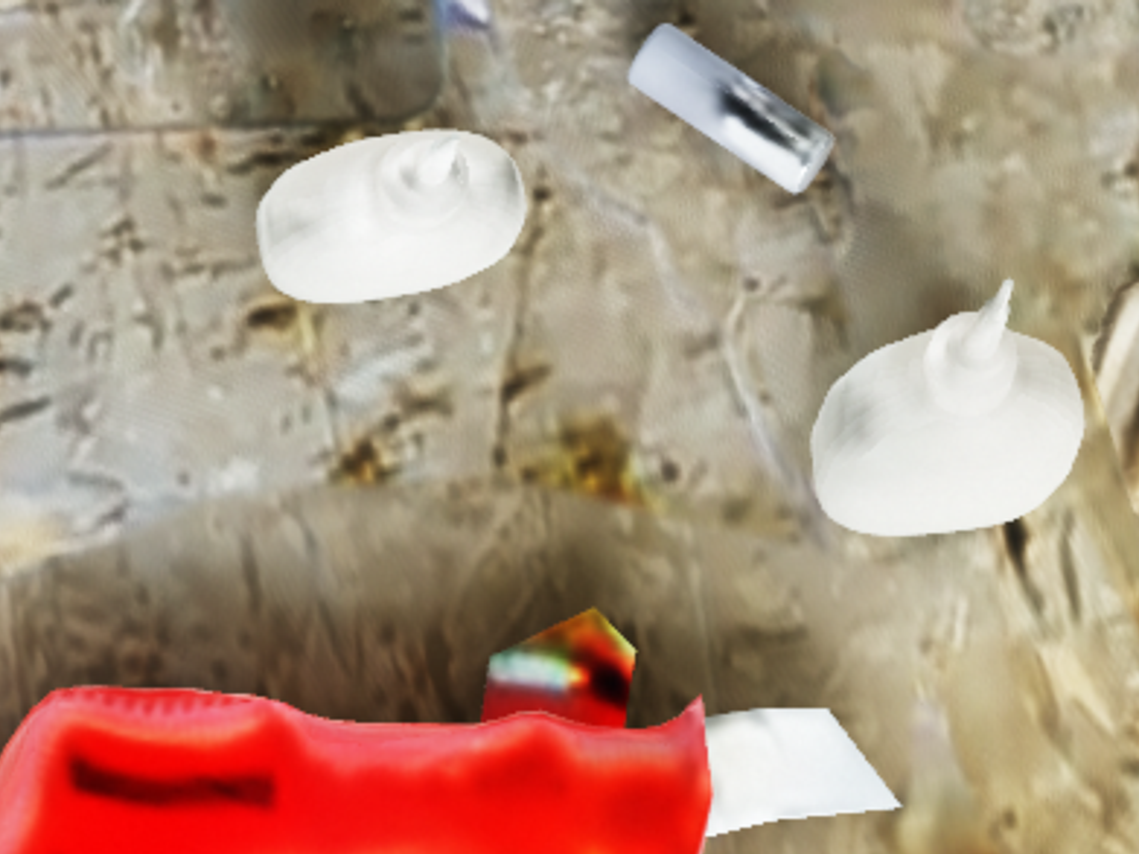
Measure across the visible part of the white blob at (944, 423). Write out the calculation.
Physical span ≈ 5.3 cm
Edges: (810, 440), (1083, 406)
Span in the image = √((1083 - 810)² + (440 - 406)²) = 275 px
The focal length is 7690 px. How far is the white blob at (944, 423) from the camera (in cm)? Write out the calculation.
Depth = focal length · physical span / span in the image = 7690 · 5.3 / 275 = 148.2 cm
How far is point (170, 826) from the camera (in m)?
1.442
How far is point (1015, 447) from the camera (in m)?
1.446
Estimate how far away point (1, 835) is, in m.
1.438
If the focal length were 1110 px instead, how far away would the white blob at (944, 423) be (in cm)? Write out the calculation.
Depth = focal length · physical span / span in the image = 1110 · 5.3 / 275 = 21.4 cm
